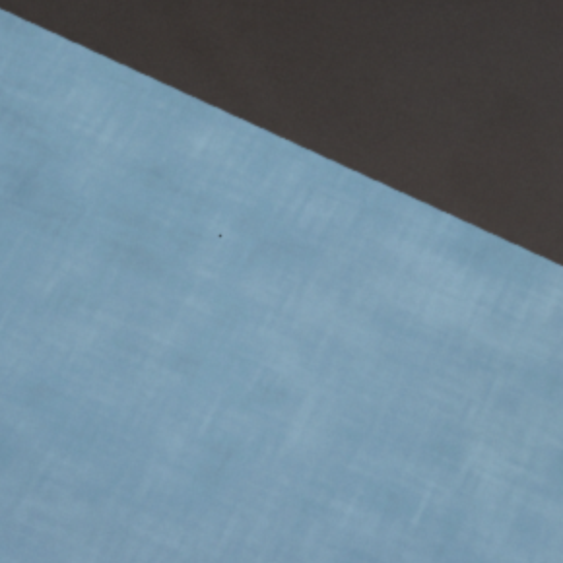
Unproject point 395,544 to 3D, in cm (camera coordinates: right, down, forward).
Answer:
(2.3, 5.4, 53.4)

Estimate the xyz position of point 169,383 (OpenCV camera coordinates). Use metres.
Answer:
(-0.023, 0.021, 0.548)

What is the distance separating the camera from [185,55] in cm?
14.5

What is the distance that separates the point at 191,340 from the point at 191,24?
41.3 centimetres

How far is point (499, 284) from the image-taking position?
0.573 metres

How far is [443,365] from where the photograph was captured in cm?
55.9

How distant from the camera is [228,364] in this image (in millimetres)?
553

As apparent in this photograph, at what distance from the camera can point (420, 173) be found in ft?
0.473

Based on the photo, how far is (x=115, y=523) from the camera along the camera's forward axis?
0.528m

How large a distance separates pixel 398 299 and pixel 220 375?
0.045 meters

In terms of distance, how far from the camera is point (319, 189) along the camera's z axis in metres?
0.580

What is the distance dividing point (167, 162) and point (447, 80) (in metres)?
0.445

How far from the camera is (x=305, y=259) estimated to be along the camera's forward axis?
570 millimetres

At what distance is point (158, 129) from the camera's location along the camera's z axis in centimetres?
58.4

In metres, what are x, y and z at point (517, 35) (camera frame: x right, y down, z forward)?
(0.012, -0.012, 0.131)
